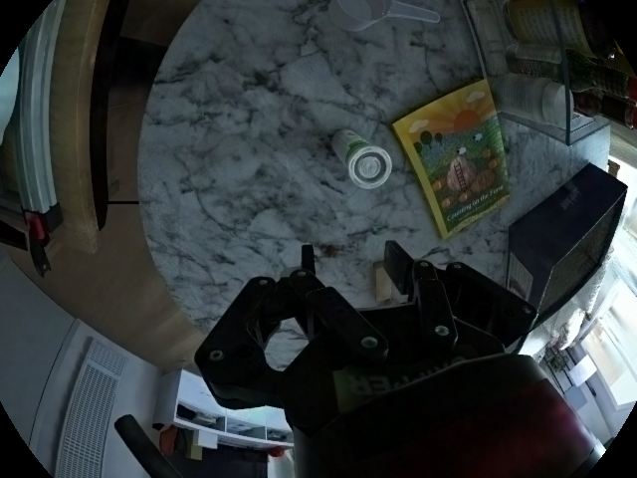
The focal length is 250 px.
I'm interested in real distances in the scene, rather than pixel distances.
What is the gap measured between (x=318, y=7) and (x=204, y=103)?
146 mm

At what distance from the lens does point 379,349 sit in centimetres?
6.6

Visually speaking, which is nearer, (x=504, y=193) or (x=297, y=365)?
(x=297, y=365)

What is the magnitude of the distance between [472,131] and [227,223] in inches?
12.32

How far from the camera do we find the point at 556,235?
0.878 ft

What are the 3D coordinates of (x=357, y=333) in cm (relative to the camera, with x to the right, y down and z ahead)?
(1.2, 3.0, 7.3)

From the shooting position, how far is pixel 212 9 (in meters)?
0.144

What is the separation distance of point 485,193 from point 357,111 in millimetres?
213

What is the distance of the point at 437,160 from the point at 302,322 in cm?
24.2

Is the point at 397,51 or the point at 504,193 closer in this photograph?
the point at 397,51

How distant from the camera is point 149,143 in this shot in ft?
0.689

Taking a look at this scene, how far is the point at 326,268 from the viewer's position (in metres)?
0.341

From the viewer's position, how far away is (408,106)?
22.5 centimetres

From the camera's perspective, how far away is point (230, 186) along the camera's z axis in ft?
0.838

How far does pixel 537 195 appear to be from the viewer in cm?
31.6

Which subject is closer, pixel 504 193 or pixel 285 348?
pixel 504 193

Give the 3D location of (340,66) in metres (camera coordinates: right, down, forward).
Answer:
(0.022, -0.167, 0.197)
